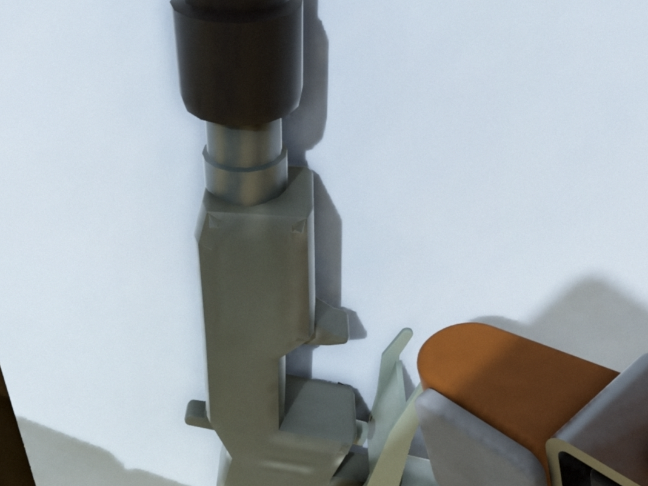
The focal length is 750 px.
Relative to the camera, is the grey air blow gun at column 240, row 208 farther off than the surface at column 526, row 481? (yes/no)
Yes.
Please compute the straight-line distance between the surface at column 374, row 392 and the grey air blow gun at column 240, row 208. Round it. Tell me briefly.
Roughly 8 cm in a straight line.
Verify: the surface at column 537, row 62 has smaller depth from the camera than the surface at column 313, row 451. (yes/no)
Yes.
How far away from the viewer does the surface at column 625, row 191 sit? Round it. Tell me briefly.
Close to 16 cm.
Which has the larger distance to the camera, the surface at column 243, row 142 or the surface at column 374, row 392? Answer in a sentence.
I think the surface at column 374, row 392.
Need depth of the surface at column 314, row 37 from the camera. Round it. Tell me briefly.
14 cm or so.
